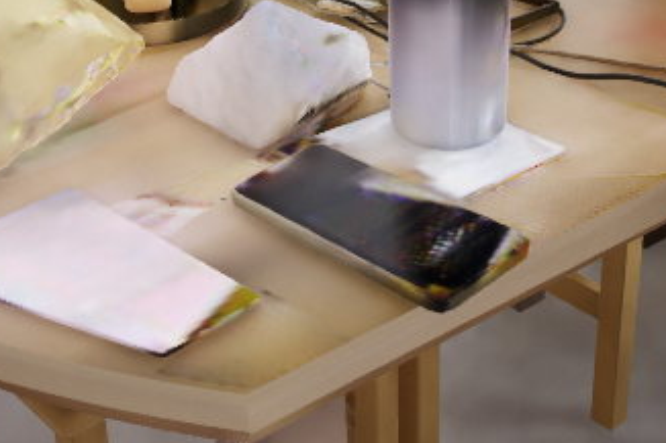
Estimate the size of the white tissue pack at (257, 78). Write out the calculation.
True size: about 10.9 cm
Edge pixels: (194, 117), (343, 26)
Size in the image = sqrt((343 - 194)^2 + (117 - 26)^2) = 175 px
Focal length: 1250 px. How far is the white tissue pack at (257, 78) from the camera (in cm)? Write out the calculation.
Distance from the camera = focal length * true size / size in the image = 1250 * 10.9 / 175 = 77.9 cm
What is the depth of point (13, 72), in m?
0.681
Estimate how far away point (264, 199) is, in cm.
67.5
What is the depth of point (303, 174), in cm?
69.5
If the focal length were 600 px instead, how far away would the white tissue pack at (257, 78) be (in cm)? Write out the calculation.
Distance from the camera = focal length * true size / size in the image = 600 * 10.9 / 175 = 37.4 cm
